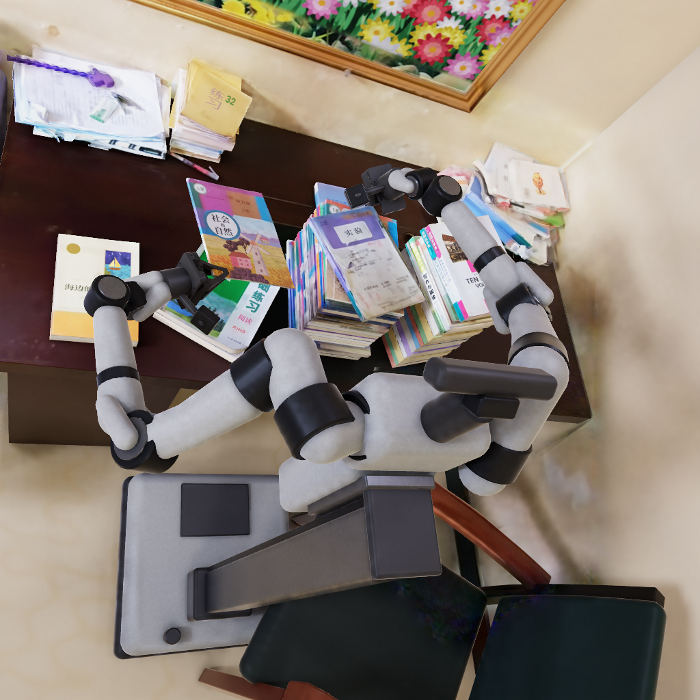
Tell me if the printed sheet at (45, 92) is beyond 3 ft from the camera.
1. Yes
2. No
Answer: 1.
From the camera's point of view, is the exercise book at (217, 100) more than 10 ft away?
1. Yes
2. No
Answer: 2.
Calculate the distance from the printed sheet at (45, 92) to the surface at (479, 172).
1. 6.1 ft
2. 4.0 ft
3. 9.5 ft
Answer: 2.
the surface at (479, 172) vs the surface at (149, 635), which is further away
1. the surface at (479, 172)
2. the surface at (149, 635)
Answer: 1.
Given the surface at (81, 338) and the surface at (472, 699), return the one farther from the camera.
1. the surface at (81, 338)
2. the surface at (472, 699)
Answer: 2.
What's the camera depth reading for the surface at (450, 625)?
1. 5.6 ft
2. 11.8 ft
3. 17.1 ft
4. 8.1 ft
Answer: 1.
